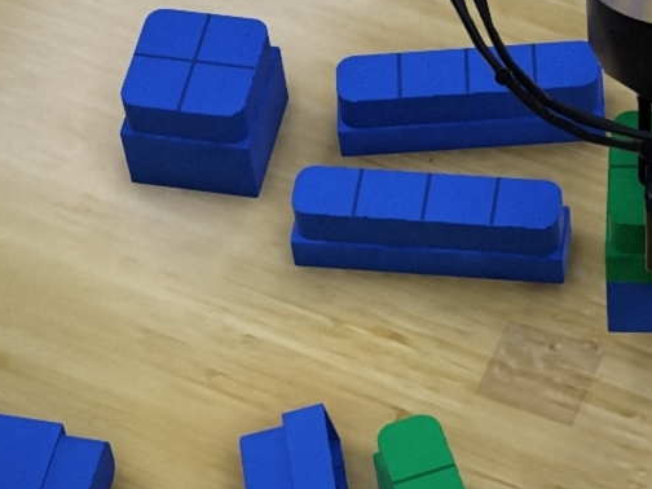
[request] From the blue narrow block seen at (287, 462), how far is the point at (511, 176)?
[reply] 0.20 m.
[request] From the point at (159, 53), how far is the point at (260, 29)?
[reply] 0.05 m.
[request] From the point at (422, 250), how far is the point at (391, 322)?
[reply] 0.04 m.
